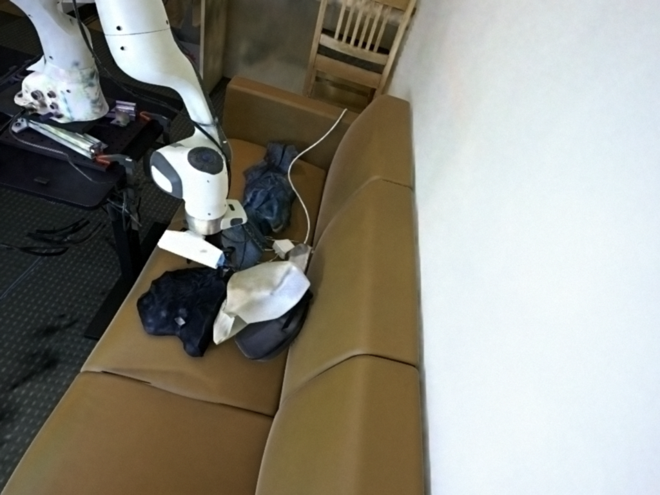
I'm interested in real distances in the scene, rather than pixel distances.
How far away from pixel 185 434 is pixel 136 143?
83.8cm

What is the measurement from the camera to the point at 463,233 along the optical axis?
2.591 ft

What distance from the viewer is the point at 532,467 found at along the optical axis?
1.453ft

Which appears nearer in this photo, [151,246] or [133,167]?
[133,167]

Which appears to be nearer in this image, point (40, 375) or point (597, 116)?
point (597, 116)

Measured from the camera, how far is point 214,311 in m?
1.068

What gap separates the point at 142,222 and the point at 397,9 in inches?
70.66

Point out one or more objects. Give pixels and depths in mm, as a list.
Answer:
- white cloth (250,295): 994 mm
- dark navy cloth (193,286): 1148 mm
- wooden seat (322,38): 2247 mm

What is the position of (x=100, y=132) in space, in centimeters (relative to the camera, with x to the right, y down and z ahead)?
(-67.8, -34.0, 117.4)

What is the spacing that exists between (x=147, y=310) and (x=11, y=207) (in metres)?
1.230

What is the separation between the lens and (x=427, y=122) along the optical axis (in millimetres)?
1298

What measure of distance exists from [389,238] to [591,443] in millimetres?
690

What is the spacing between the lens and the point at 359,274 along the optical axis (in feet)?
3.102

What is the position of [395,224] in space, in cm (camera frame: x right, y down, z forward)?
(17.6, -6.2, 106.8)

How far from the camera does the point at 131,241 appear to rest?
1.485 metres

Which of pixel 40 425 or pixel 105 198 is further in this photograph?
pixel 40 425

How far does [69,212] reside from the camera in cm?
185.2

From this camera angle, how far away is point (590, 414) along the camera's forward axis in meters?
0.386
